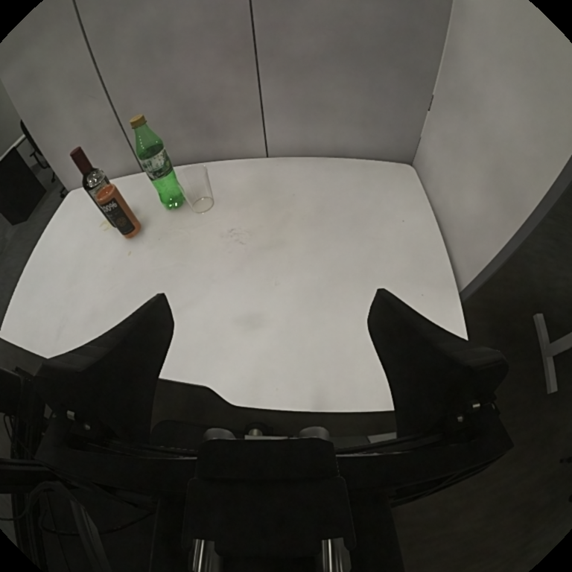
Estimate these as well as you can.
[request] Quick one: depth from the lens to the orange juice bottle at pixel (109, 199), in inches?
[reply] 16.9 in.
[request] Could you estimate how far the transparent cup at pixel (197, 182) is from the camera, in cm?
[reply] 46.7 cm.
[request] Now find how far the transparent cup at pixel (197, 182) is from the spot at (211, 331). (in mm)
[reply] 292 mm.
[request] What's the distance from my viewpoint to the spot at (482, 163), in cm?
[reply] 31.8 cm.
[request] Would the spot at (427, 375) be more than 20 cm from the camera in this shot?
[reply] No.
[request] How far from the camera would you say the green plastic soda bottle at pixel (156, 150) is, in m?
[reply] 0.426 m.
